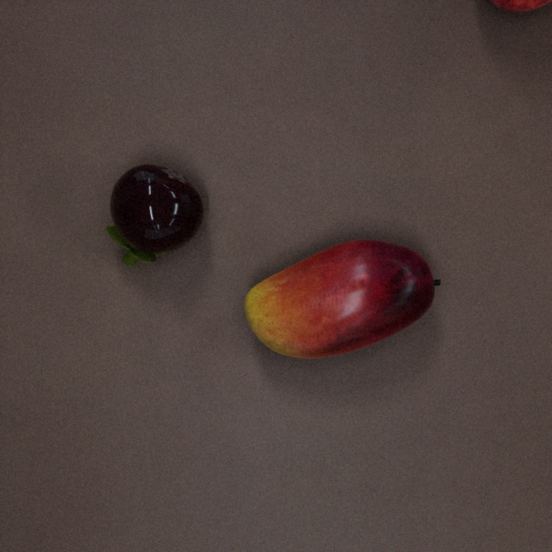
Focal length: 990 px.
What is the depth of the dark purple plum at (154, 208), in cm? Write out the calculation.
True size ≈ 6.7 cm
Opposite edges: (107, 232), (196, 188)
Apparent size = √((196 - 107)² + (232 - 188)²) = 99 px
Distance from the camera = focal length · true size / apparent size = 990 · 6.7 / 99 = 67.0 cm
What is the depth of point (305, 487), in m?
0.66
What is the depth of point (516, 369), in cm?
65.8
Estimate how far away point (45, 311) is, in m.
0.68
